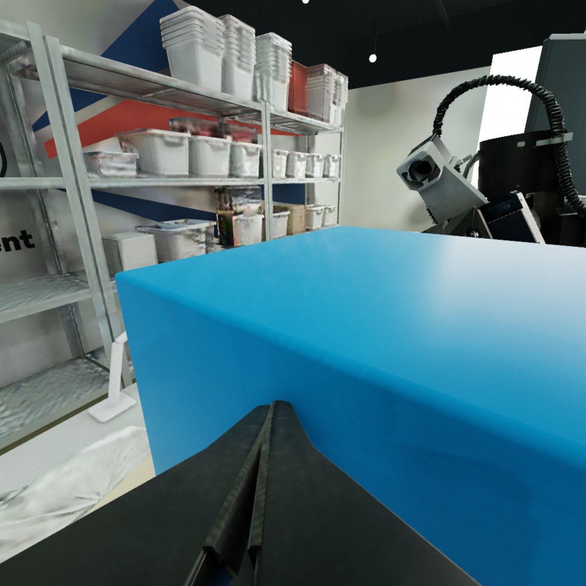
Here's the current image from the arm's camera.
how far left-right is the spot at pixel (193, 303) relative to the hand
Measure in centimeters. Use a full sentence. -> The left/right displacement of the spot at pixel (193, 303) relative to the tool tip is 2.9 cm to the left.
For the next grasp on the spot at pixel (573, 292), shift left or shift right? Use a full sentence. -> Relative to my fingers, the spot at pixel (573, 292) is on my right.
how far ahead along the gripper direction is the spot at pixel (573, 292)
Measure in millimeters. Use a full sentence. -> The forward offset of the spot at pixel (573, 292) from the gripper's fingertips along the approach axis is 34 mm.
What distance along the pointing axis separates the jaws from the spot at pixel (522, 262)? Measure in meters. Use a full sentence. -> Measured along the approach axis, the fingertips are short of the spot at pixel (522, 262) by 0.076 m.
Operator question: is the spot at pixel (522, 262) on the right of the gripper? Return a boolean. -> True
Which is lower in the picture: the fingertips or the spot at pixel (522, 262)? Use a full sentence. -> In the picture, the fingertips appear lower than the spot at pixel (522, 262).
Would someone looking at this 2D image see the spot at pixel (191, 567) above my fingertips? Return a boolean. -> False.
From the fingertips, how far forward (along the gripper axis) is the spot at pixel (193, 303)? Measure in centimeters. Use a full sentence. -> Looking down the gripper's axis, the fingertips are behind the spot at pixel (193, 303) by 2.7 cm.
